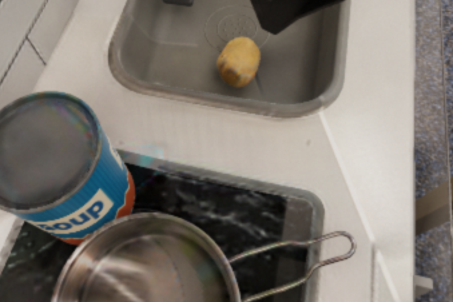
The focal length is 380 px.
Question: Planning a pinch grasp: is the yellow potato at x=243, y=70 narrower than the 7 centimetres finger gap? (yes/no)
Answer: yes

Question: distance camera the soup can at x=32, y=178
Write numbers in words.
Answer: eighteen centimetres

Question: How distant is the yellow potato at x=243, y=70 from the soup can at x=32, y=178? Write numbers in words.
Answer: twenty-one centimetres

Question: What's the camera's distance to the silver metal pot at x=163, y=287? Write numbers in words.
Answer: twenty-three centimetres

